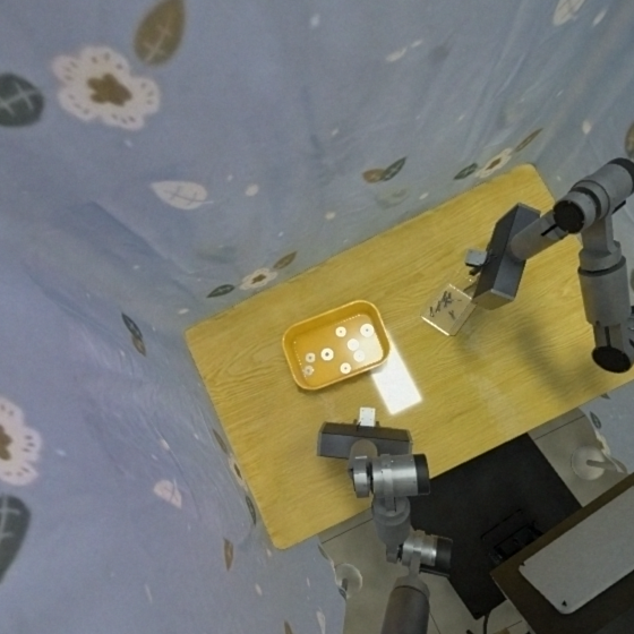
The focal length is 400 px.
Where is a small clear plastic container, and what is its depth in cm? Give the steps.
Position in the image: (452, 283)
Edges: (434, 326), (468, 279)
Size in the image = sqrt((468 - 434)^2 + (326 - 279)^2) = 58 px
Real size: about 14.4 cm
Depth = focal length * real size / size in the image = 400 * 14.4 / 58 = 99.3 cm
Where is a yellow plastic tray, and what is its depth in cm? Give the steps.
Position in the image: (359, 315)
Edges: (288, 363), (384, 326)
Size in the image = sqrt((384 - 288)^2 + (363 - 326)^2) = 103 px
Real size: about 24.3 cm
Depth = focal length * real size / size in the image = 400 * 24.3 / 103 = 94.4 cm
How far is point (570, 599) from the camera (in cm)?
44.5
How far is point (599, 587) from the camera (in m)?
0.43
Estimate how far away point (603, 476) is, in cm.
161.8
